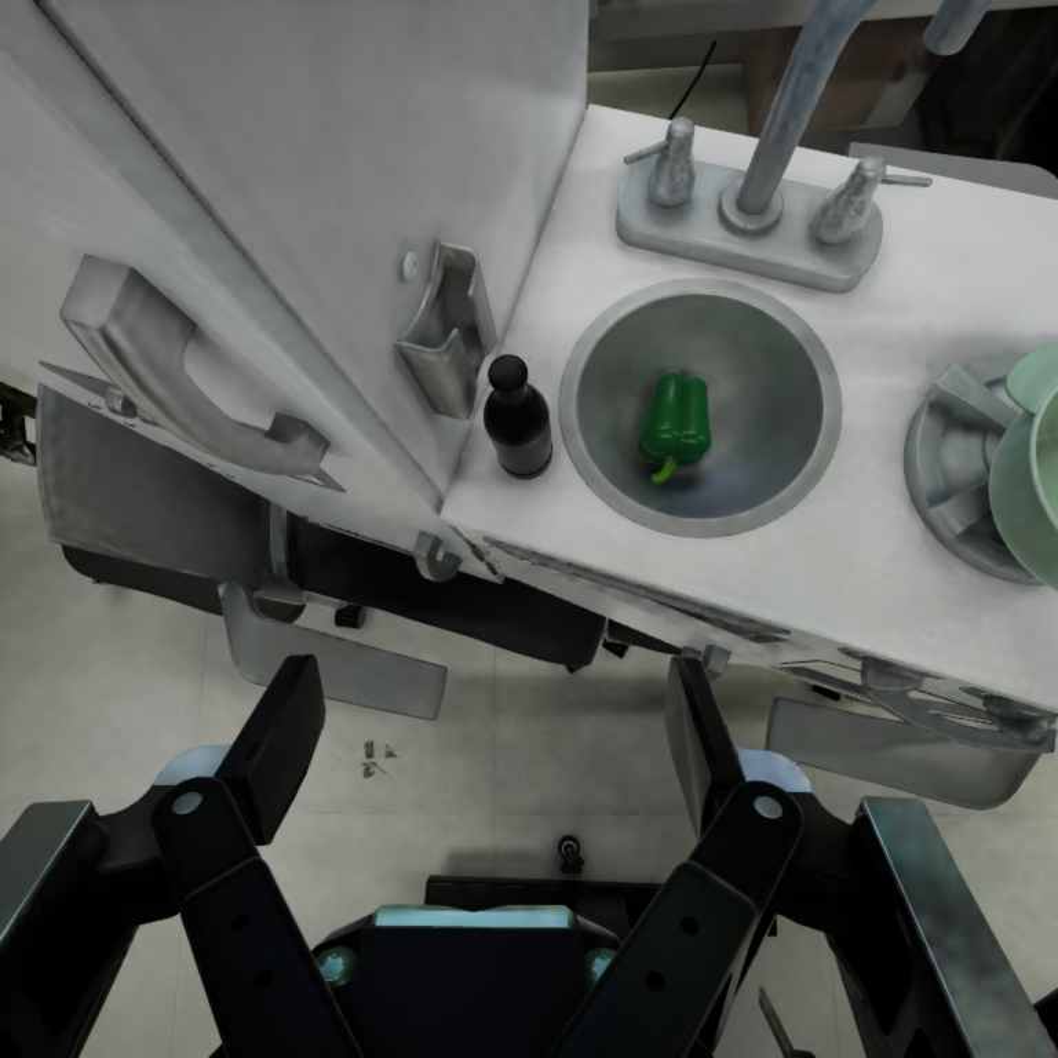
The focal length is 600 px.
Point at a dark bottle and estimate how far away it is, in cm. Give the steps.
Location: (513, 422)
Opposite edges: (483, 419), (549, 414)
Apparent span = sqrt((549 - 483)^2 + (419 - 414)^2) = 66 px
Actual span: about 3.2 cm
Depth = focal length * actual span / apparent span = 600 * 3.2 / 66 = 29.1 cm
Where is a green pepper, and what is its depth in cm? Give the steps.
Location: (685, 415)
Opposite edges: (673, 371), (673, 472)
Apparent span = 472 - 371 = 101 px
Actual span: about 6.5 cm
Depth = focal length * actual span / apparent span = 600 * 6.5 / 101 = 38.6 cm
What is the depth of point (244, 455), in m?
0.209
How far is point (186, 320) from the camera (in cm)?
16.3
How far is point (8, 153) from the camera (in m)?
0.110
